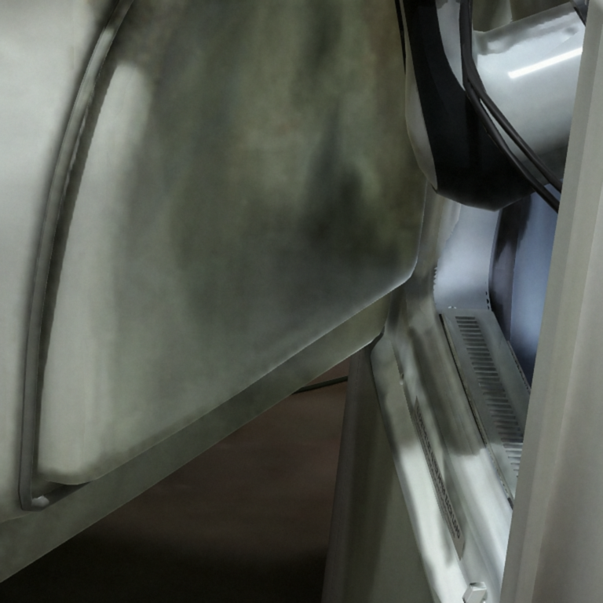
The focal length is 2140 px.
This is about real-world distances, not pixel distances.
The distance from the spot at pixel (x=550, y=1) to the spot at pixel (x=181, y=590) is 3 ft.
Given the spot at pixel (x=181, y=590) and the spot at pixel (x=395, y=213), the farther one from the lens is the spot at pixel (x=181, y=590).
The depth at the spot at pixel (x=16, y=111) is 4 ft.
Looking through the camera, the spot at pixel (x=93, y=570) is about 7 ft away.
